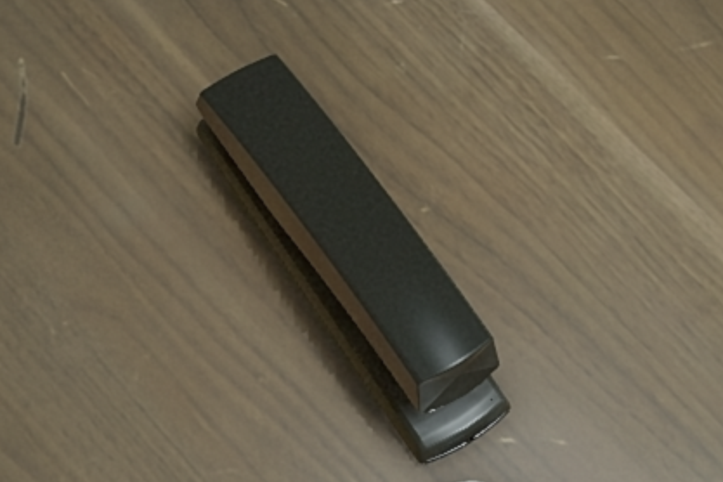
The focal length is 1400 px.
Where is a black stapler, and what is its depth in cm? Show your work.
Location: (332, 233)
Opposite edges: (236, 71), (482, 435)
Span in pixels = √((482 - 236)² + (435 - 71)²) = 439 px
Physical span ≈ 15.4 cm
Depth = focal length × physical span / span in pixels = 1400 × 15.4 / 439 = 49.1 cm
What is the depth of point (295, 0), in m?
0.55
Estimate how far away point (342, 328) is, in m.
0.48
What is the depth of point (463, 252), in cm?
51.3
